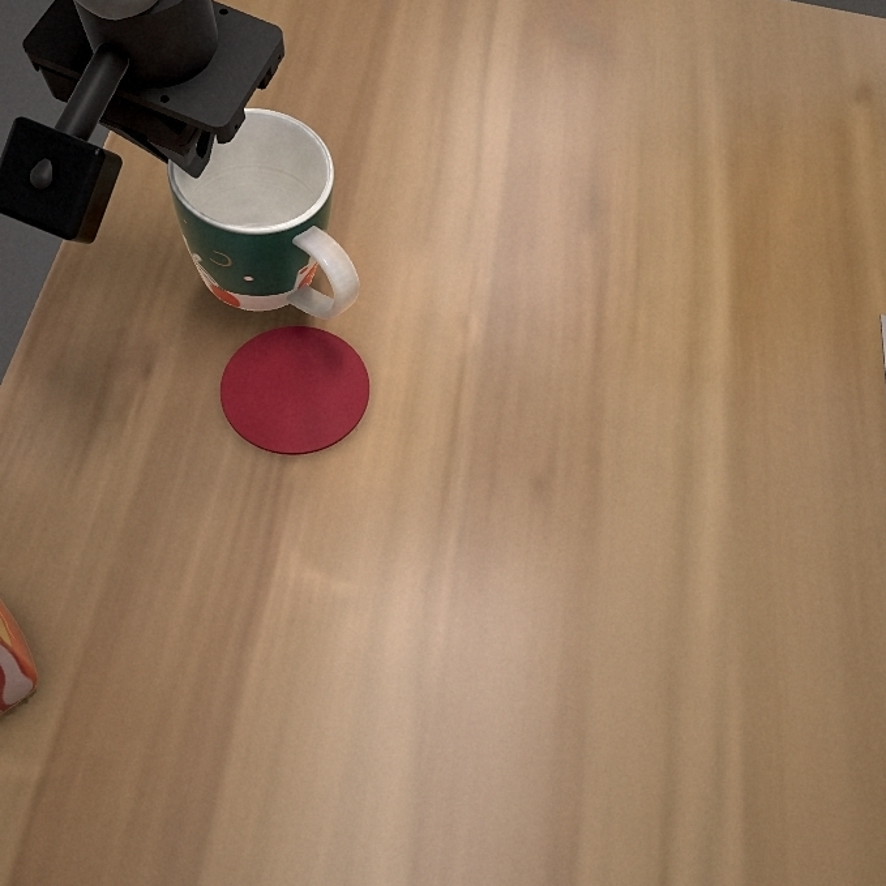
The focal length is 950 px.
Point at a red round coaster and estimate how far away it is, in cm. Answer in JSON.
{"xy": [292, 392], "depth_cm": 56.8}
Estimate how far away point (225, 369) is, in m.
0.569
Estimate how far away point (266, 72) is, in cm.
45.8
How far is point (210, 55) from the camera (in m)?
0.441
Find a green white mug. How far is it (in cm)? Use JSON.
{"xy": [230, 230], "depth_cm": 49.3}
